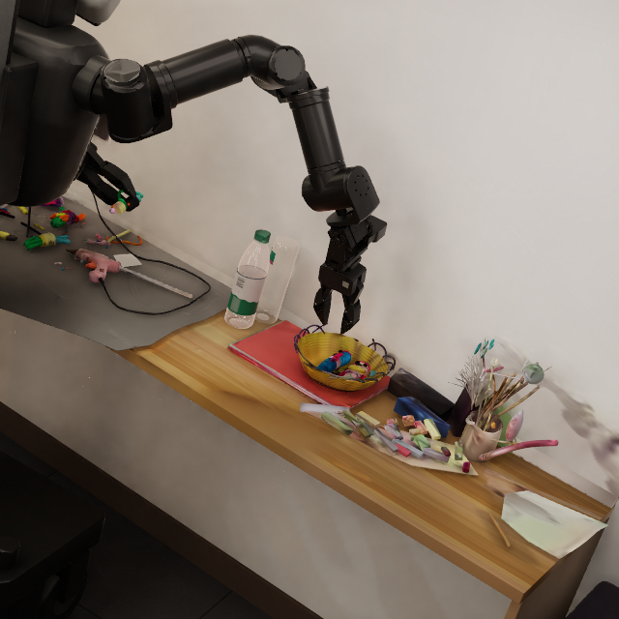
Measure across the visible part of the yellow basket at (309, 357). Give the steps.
Physical span: about 21.0 cm
Edges: (295, 348), (388, 374)
Span in pixels = sqrt((388 - 295)^2 + (374 - 348)^2) = 97 px
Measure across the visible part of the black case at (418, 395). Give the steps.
Physical span: about 14.8 cm
Edges: (391, 377), (449, 415)
Span in pixels = sqrt((449 - 391)^2 + (415 - 377)^2) = 69 px
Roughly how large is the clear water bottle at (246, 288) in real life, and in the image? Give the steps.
Physical span: about 20.0 cm
Edges: (235, 327), (259, 243)
Span in pixels = sqrt((259 - 235)^2 + (327 - 243)^2) = 87 px
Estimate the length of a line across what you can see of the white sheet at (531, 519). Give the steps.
Physical span: about 16.7 cm
Edges: (502, 507), (584, 542)
Span in pixels = sqrt((584 - 502)^2 + (542 - 507)^2) = 89 px
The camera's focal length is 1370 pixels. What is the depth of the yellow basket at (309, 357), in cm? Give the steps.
Depth = focal length * physical span / span in pixels = 1370 * 21.0 / 97 = 296.6 cm
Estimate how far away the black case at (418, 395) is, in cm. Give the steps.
Depth = focal length * physical span / span in pixels = 1370 * 14.8 / 69 = 293.9 cm
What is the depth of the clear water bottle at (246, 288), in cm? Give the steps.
Depth = focal length * physical span / span in pixels = 1370 * 20.0 / 87 = 314.9 cm
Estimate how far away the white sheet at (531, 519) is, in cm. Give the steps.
Depth = focal length * physical span / span in pixels = 1370 * 16.7 / 89 = 257.1 cm
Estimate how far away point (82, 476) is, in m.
3.585
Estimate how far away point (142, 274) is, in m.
3.065
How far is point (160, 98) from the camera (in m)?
2.491
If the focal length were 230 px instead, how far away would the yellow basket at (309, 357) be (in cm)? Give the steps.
Depth = focal length * physical span / span in pixels = 230 * 21.0 / 97 = 49.8 cm
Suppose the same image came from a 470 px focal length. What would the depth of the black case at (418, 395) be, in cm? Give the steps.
Depth = focal length * physical span / span in pixels = 470 * 14.8 / 69 = 100.8 cm
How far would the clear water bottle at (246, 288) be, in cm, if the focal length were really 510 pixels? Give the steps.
Depth = focal length * physical span / span in pixels = 510 * 20.0 / 87 = 117.2 cm
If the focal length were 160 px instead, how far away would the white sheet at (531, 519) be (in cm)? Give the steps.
Depth = focal length * physical span / span in pixels = 160 * 16.7 / 89 = 30.0 cm
